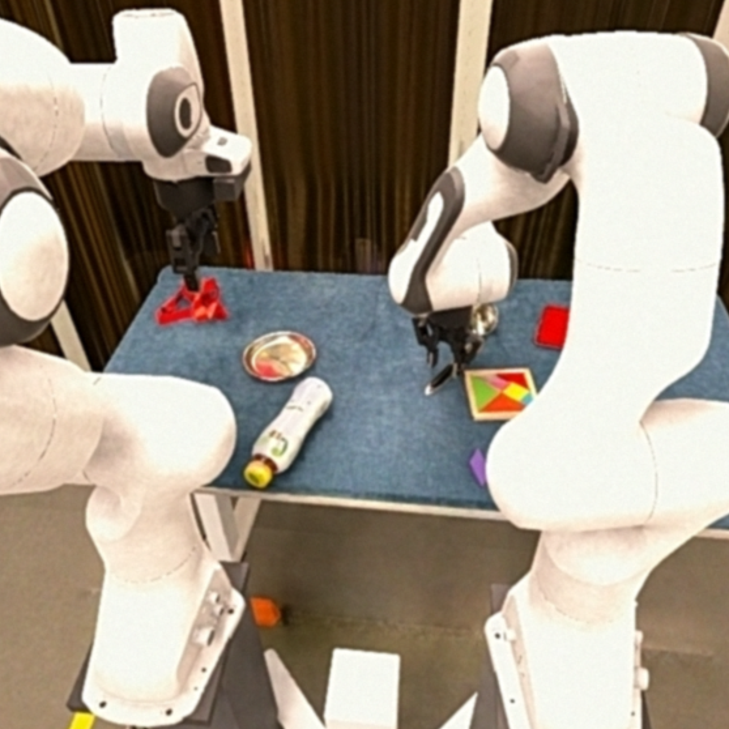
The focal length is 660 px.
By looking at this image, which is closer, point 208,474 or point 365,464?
point 208,474

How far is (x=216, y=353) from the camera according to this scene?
127.0 cm

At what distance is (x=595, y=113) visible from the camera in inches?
20.44

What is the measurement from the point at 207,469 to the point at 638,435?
0.39 metres

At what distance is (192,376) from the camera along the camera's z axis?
1221 millimetres

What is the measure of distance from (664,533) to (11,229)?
22.68 inches

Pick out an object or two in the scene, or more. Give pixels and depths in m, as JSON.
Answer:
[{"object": "white bottle", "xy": [308, 406], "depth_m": 1.086}, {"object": "tangram board", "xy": [487, 376], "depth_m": 1.205}, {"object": "red ribbon", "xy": [213, 305], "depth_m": 1.344}, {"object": "silver metal plate", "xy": [281, 362], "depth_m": 1.246}]

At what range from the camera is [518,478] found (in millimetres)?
568

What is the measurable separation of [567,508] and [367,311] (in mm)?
846

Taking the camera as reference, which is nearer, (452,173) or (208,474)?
(208,474)

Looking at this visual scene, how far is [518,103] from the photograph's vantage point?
20.71 inches

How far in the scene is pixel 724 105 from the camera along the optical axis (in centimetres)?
55.0

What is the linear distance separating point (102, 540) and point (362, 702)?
1.135 ft

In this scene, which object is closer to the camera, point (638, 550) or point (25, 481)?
point (25, 481)

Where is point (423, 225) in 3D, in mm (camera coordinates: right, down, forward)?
(75, -175, 830)

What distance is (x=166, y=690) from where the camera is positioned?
0.76 metres

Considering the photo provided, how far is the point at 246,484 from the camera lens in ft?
3.41

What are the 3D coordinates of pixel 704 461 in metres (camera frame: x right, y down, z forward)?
(0.289, 0.082, 0.564)
